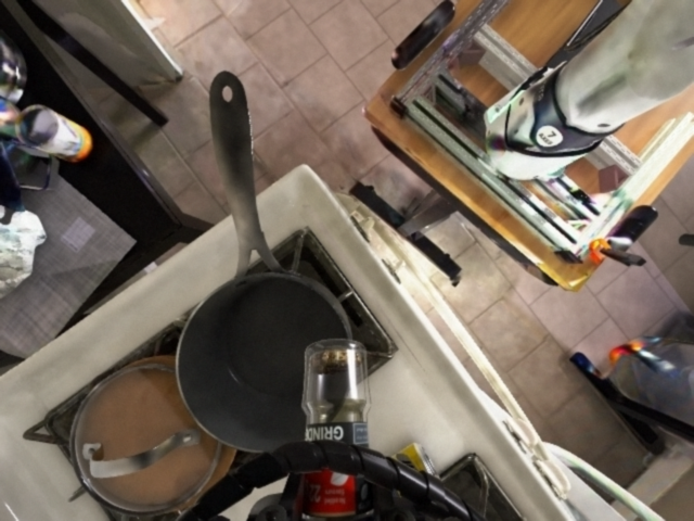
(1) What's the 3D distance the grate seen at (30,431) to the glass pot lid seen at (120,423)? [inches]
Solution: 5.8in
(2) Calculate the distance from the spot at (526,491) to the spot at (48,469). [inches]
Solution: 25.6in
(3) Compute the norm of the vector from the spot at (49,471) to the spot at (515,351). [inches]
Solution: 61.9in
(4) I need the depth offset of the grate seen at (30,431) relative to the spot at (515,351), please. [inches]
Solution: -37.8in
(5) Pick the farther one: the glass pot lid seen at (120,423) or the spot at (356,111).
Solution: the spot at (356,111)
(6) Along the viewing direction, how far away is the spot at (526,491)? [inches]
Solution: 13.8in
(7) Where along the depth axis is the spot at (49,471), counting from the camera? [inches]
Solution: 13.1in
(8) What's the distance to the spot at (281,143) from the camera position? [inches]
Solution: 50.1in
